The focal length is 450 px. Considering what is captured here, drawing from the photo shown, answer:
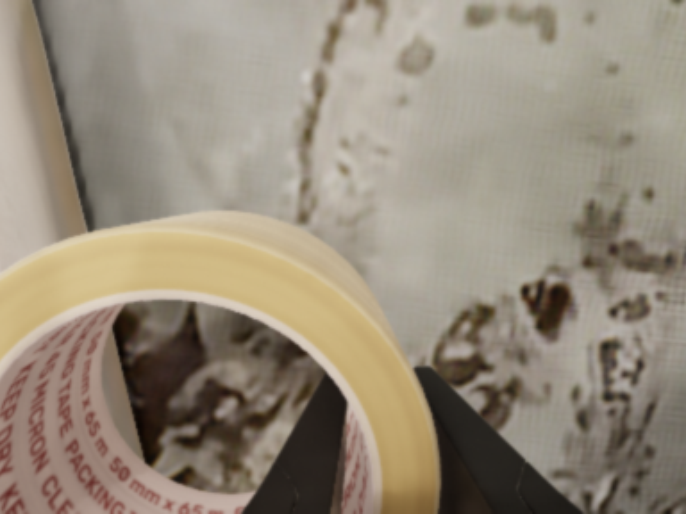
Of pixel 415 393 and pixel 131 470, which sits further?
pixel 131 470

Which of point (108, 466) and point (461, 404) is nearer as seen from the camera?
point (461, 404)

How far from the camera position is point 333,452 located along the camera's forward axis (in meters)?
0.078

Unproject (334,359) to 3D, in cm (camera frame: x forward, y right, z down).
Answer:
(7.8, -0.1, 1.8)

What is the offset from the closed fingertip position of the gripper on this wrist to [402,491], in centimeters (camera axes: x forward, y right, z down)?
(-2.9, 0.4, 1.2)

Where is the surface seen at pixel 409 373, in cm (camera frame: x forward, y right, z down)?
(7.9, 1.2, 2.1)

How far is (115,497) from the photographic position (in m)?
0.114

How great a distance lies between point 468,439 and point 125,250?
0.068 m

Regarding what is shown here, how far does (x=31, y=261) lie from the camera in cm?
7.3

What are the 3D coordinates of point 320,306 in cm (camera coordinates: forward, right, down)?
(7.6, -0.4, 0.8)

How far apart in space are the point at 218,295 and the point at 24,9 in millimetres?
149

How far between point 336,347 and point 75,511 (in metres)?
0.079

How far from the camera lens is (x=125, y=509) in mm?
114

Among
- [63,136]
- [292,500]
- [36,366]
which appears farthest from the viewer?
[63,136]

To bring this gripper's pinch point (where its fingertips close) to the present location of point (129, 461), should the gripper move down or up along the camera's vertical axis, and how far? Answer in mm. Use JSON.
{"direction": "down", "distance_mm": 28}

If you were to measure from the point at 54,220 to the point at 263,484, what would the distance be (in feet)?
0.421

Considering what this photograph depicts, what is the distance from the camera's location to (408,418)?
0.263ft

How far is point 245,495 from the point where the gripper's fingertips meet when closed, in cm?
5.8

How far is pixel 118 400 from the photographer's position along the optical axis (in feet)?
0.559

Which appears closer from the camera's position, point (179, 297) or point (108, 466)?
point (179, 297)

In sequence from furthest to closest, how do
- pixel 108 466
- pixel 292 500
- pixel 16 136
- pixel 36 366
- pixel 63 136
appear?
1. pixel 63 136
2. pixel 16 136
3. pixel 108 466
4. pixel 36 366
5. pixel 292 500

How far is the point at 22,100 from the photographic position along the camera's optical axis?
14.5 centimetres

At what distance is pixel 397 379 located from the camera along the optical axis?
3.11 inches

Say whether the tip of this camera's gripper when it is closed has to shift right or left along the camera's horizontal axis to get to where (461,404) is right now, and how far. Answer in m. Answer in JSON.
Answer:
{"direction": "right", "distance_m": 0.017}

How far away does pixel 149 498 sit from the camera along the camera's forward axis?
12.2cm

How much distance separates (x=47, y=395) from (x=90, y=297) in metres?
0.043

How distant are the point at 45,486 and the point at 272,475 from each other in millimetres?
62
